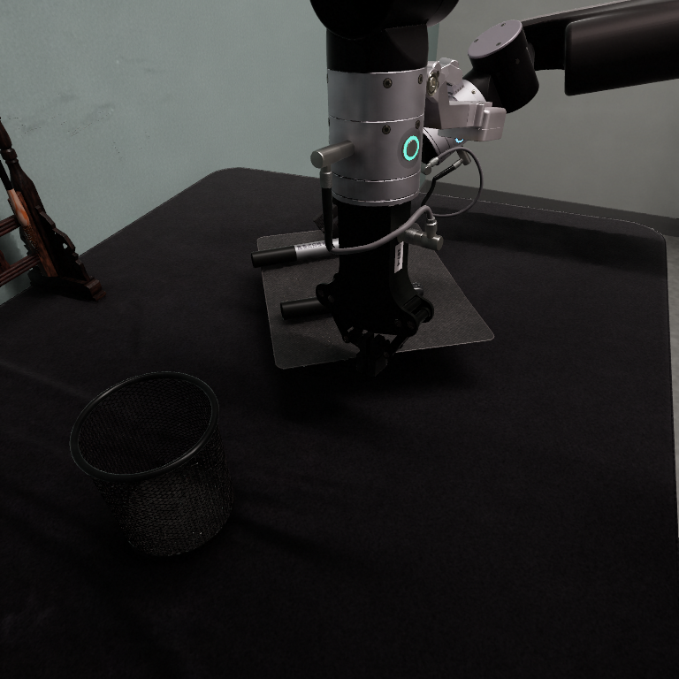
**Question:** I need to know: is the black mesh pen holder near x=158, y=508 over 6.2 inches from the camera?
(A) Yes
(B) No
**Answer:** A

**Question:** What's the distance to the black silver marker near x=293, y=308 from the camera position?
(A) 11.1 inches
(B) 17.8 inches
(C) 6.9 inches
**Answer:** B

**Question:** Between the spot at pixel x=90, y=33 and the spot at pixel x=563, y=521, which is at greater depth?
(A) the spot at pixel x=90, y=33
(B) the spot at pixel x=563, y=521
**Answer:** A

**Question:** Tell me how far it is between the spot at pixel x=563, y=521 and the black silver marker near x=293, y=308.
(A) 10.8 inches
(B) 1.0 inches
(C) 4.9 inches
(D) 2.2 inches
**Answer:** A

**Question:** Distance of the spot at pixel x=656, y=356 from the lens?
(A) 19.5 inches
(B) 37.7 inches
**Answer:** A

**Question:** depth from camera for the spot at pixel x=505, y=333
(A) 20.8 inches
(B) 38.8 inches
**Answer:** A

